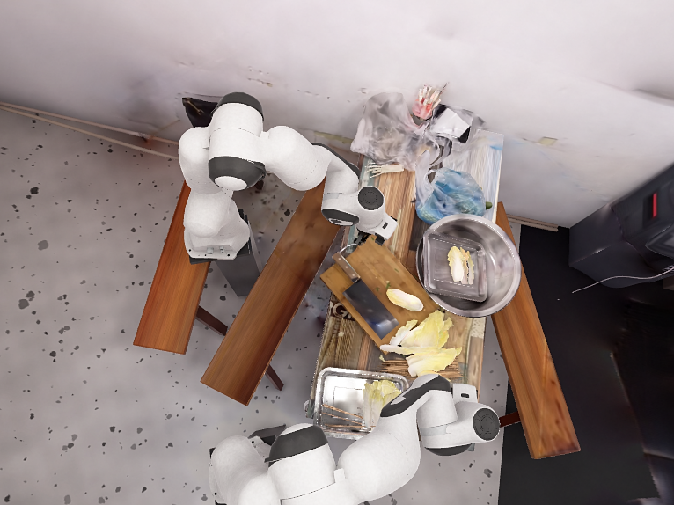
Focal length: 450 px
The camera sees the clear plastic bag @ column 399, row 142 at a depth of 1.68 meters.
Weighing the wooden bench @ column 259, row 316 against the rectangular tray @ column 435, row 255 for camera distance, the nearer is the rectangular tray.
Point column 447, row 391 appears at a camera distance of 1.07 meters.
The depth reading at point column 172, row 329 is 1.76 meters.
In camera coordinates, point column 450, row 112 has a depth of 1.73 meters.
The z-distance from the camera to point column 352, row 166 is 1.28 meters.
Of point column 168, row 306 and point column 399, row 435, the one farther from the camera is point column 168, row 306.
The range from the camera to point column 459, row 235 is 1.67 meters.
